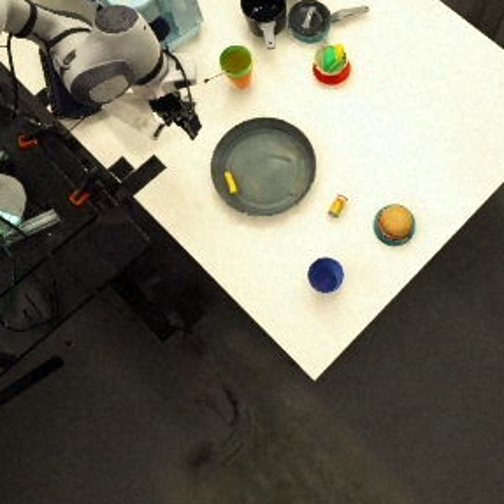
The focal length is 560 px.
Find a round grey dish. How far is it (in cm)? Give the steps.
Pixel: (246, 150)
Endpoints: (211, 167), (316, 167)
Size in pixels = 316 - 211 = 105 px
Actual size ~ 24.9 cm
Distance = focal length * actual size / size in pixels = 560 * 24.9 / 105 = 132.8 cm
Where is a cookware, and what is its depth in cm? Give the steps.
Pixel: (309, 13)
Endpoints: (288, 19), (331, 19)
Size in pixels = 331 - 288 = 43 px
Actual size ~ 10.9 cm
Distance = focal length * actual size / size in pixels = 560 * 10.9 / 43 = 142.0 cm
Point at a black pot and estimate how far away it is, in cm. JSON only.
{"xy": [273, 21], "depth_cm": 137.5}
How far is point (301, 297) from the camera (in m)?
1.268
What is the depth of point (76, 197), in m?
1.303
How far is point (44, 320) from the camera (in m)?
1.225
